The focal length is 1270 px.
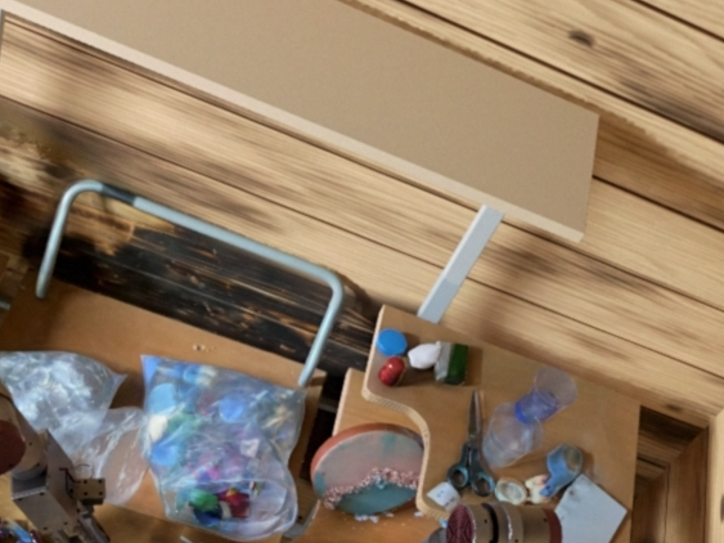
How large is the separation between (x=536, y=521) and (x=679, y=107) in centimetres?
57.9

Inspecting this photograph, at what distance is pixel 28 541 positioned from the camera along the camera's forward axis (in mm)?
1606

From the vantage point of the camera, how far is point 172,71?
1.375m

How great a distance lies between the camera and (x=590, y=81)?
5.128 feet

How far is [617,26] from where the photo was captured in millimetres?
1498

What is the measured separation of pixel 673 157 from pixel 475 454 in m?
0.471

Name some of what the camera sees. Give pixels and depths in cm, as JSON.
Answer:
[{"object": "white paper packet", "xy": [592, 511], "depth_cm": 170.1}, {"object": "blue stained plastic cup", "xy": [558, 389], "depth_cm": 178.1}]

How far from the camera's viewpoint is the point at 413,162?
1399mm

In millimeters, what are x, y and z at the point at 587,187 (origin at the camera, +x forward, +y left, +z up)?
(1469, -261, 98)

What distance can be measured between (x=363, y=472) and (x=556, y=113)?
0.550 m

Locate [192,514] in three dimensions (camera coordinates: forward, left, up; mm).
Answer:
(1738, 228, -329)

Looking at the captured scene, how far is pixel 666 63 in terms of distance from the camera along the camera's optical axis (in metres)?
1.520

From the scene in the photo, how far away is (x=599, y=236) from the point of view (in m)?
1.745

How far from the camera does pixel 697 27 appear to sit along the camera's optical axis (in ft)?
4.845
